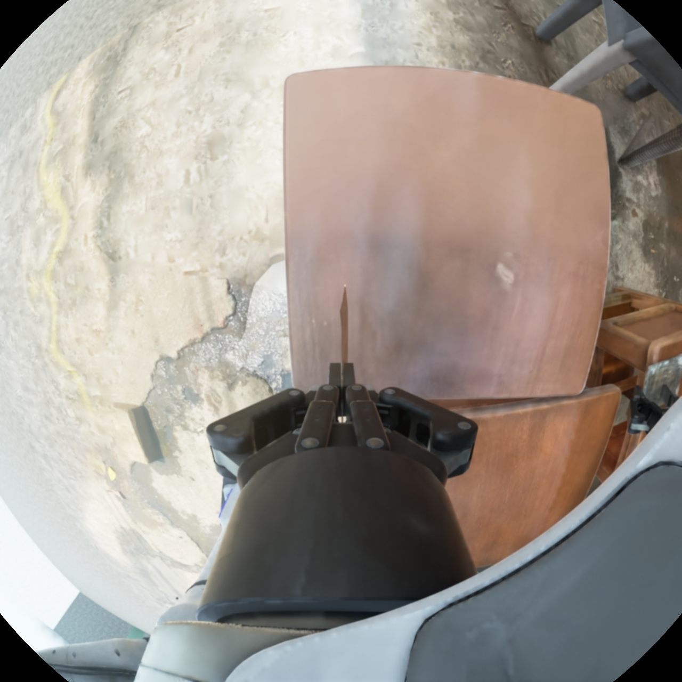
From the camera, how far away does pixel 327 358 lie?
35.2 cm

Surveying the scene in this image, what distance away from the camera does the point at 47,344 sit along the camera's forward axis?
3.340 feet

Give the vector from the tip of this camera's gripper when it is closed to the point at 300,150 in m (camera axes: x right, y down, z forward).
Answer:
(-0.044, -0.233, 0.066)

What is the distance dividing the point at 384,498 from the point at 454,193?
1.004 feet

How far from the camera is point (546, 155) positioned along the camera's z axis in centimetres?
23.8

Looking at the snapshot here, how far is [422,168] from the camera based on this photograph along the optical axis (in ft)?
0.887

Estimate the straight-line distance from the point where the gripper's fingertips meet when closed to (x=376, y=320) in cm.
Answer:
13.2

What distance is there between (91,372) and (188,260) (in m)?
0.776

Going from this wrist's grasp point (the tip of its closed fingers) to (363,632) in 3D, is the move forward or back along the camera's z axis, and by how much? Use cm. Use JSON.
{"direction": "back", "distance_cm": 19.3}

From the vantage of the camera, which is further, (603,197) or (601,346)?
(601,346)

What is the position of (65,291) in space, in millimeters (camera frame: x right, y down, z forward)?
(-1199, -215, 909)

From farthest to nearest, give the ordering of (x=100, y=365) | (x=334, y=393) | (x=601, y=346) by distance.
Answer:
(x=100, y=365) > (x=601, y=346) > (x=334, y=393)

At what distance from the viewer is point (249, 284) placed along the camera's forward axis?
0.821 metres

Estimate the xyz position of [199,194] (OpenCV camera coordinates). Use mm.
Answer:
(-420, -436, 752)

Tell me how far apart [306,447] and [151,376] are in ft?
3.630

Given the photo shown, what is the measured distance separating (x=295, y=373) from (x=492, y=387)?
0.802 feet

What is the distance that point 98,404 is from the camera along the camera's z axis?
3.487 ft

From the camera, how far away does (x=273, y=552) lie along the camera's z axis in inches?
1.87

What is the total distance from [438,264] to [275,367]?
0.682 meters

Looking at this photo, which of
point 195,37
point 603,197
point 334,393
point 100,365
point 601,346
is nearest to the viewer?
point 334,393

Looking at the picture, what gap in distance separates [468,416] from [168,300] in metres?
0.918

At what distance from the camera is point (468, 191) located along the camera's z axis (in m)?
0.270

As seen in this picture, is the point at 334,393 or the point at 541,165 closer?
the point at 334,393

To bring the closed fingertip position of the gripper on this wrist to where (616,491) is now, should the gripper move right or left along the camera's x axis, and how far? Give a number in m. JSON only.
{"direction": "right", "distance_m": 0.023}

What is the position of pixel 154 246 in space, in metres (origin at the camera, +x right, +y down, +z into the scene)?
(-0.604, -0.305, 0.814)

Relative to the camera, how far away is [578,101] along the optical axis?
0.200 m

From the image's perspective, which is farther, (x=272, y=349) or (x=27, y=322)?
(x=27, y=322)
